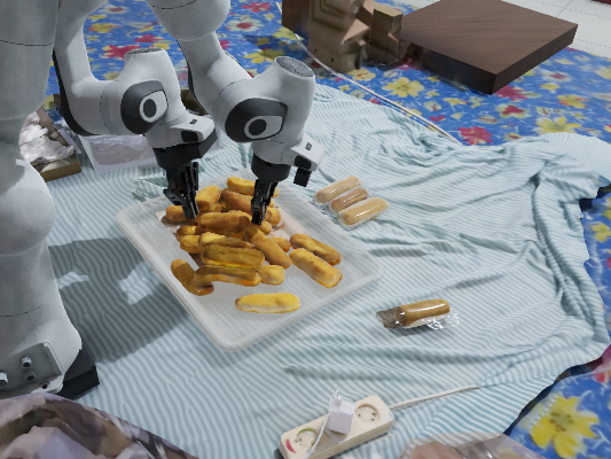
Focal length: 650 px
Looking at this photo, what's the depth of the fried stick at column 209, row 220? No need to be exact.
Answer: Roughly 132 centimeters.
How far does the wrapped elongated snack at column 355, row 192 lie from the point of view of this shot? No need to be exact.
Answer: Close to 146 centimeters.
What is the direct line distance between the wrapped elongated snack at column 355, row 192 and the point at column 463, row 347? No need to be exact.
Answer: roughly 45 centimeters
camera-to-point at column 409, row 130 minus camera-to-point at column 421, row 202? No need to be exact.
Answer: The point at column 409, row 130 is farther by 25 centimeters.
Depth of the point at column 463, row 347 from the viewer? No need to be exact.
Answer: Approximately 117 centimeters.
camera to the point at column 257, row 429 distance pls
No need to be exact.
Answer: Approximately 101 centimeters.
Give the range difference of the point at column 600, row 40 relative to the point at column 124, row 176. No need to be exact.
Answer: 86 centimeters behind.
